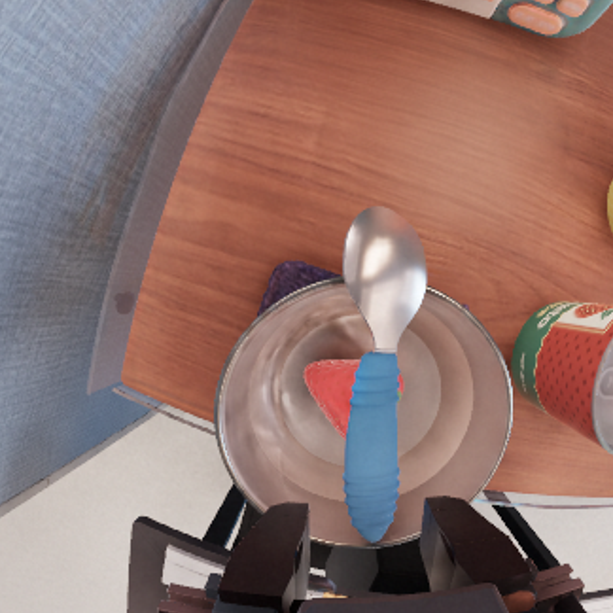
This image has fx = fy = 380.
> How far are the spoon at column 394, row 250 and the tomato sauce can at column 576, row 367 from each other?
9 centimeters
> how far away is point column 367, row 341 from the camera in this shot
Roughly 19 centimeters.
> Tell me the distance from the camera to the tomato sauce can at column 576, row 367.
About 13 centimeters.
